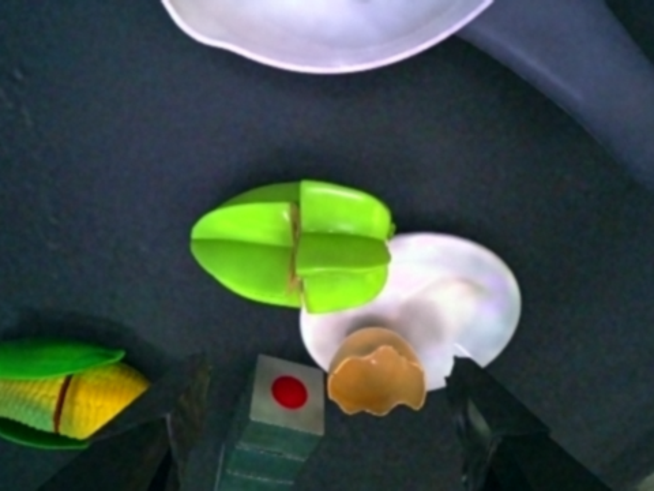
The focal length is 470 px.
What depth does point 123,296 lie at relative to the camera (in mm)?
217

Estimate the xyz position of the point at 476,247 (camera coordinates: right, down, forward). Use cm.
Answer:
(6.0, 0.1, 18.9)

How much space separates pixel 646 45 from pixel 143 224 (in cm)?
19.5

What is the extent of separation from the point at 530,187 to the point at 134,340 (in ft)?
0.649

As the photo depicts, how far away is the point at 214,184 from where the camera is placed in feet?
0.604

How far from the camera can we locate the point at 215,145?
17.5cm

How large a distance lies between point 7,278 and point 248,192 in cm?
12.5

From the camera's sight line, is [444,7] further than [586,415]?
No

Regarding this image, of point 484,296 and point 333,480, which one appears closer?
point 484,296

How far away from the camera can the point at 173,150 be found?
0.576 ft

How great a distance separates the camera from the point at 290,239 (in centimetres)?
15.8

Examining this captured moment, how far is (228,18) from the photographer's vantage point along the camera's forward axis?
5.19 inches

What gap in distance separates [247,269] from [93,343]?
0.127 metres

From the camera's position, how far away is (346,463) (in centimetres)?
30.1

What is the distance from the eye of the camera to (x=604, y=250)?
0.206 m

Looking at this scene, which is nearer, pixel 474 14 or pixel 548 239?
pixel 474 14

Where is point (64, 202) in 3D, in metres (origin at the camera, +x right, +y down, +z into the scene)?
(-0.107, -0.018, 0.188)
